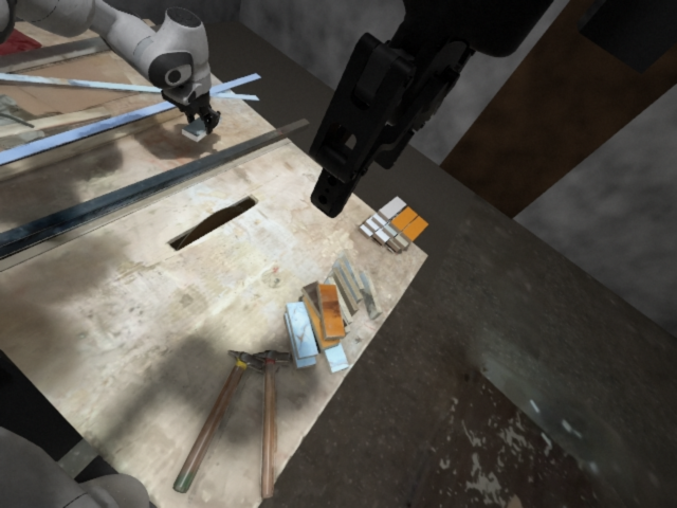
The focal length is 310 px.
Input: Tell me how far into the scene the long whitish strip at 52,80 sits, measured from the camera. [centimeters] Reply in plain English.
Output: It's about 96.6 cm away.
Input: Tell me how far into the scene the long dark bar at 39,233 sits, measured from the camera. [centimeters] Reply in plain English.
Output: It's about 69.7 cm away.
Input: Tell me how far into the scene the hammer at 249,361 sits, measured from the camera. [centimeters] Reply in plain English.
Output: It's about 70.8 cm away.
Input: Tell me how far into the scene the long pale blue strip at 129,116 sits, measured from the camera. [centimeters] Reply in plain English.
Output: It's about 101.6 cm away.
